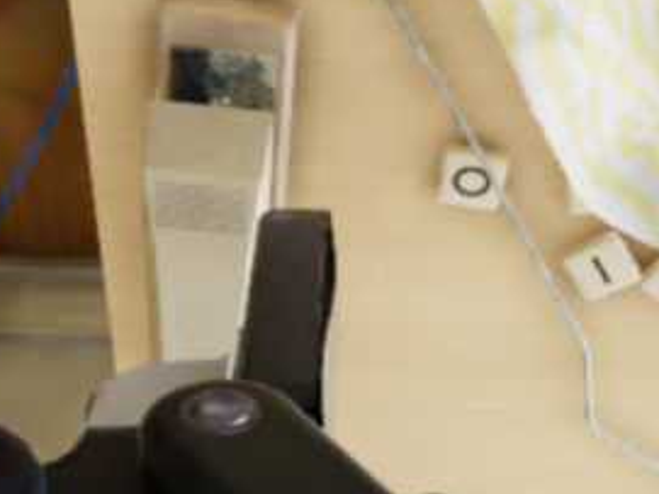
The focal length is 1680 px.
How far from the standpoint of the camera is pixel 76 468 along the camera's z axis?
0.406 feet

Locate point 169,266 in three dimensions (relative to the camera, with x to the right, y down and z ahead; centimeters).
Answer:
(-4.3, 0.5, 45.7)

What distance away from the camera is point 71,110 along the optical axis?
1369 mm

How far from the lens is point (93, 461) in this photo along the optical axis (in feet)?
0.41

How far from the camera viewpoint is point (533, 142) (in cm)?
49.1

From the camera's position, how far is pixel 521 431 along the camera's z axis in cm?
55.7

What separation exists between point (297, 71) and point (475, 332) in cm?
10.8

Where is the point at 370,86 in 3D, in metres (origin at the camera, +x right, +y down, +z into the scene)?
(0.012, -0.046, 0.483)

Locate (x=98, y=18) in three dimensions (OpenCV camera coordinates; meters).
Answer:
(-0.065, -0.064, 0.476)

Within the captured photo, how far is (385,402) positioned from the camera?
55.3cm

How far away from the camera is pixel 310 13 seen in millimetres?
471

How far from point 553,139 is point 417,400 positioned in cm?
16.1

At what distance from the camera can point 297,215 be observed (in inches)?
6.21

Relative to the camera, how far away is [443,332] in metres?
0.53
